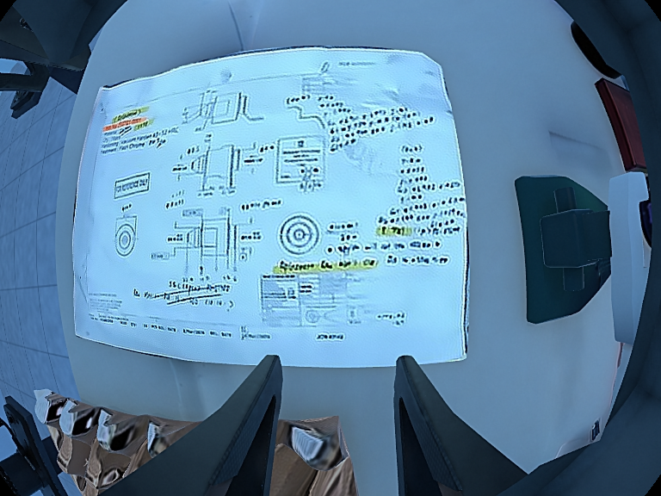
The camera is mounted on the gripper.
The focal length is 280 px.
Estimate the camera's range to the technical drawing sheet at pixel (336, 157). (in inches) Somewhere near 6.2 inches.
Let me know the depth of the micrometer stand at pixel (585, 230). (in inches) It's about 4.2 inches away.
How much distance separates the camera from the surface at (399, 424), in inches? About 3.2 inches.
